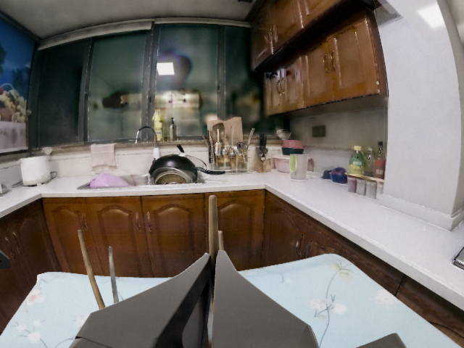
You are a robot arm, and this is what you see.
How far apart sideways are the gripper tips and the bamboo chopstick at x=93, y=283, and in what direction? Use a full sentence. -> The horizontal offset in the image from the tool tip to the bamboo chopstick at x=93, y=283 is 118 mm to the left.
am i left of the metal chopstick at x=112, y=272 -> No
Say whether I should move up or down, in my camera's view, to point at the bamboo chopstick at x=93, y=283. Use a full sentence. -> To face the bamboo chopstick at x=93, y=283 head-on, the arm should shift in its camera frame down.
